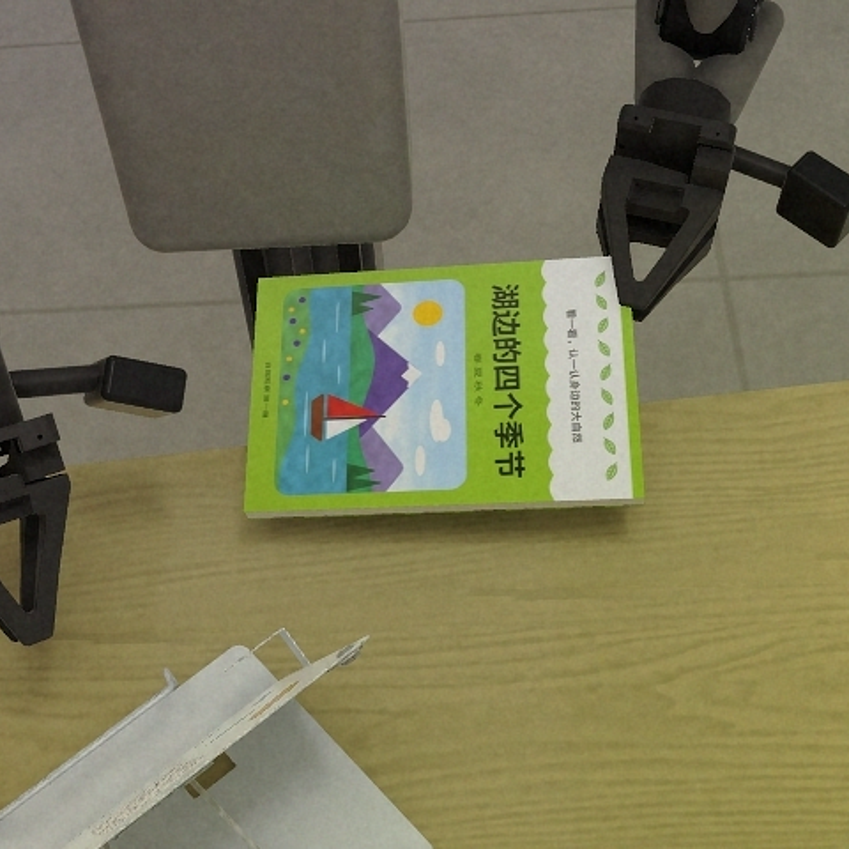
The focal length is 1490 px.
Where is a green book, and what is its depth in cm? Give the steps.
Pixel: (471, 382)
Edges: (251, 394), (636, 380)
Span in the image = sqrt((636 - 251)^2 + (394 - 380)^2) = 385 px
Physical span ≈ 21.3 cm
Depth = focal length * physical span / span in the image = 1490 * 21.3 / 385 = 82.4 cm
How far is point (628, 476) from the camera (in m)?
0.781
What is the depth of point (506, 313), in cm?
83.7
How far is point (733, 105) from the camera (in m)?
0.876
